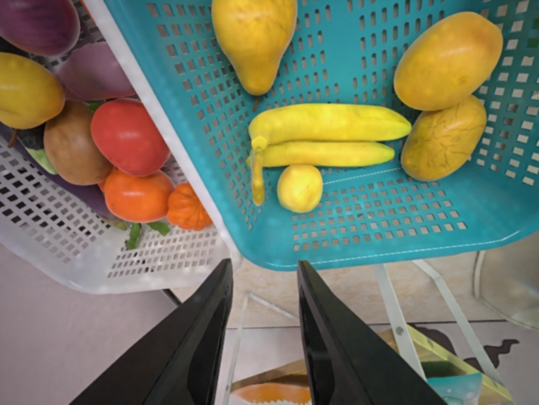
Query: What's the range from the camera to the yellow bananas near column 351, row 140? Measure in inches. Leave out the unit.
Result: 9.1
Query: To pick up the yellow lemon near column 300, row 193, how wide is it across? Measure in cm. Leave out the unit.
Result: 5.0
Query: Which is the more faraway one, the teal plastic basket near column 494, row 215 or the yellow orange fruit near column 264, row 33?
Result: teal plastic basket
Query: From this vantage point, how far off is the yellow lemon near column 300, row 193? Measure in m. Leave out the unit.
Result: 0.231
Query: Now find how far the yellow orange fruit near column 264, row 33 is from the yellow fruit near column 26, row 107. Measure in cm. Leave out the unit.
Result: 20.0
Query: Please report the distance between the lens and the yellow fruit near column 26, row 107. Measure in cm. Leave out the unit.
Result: 17.9
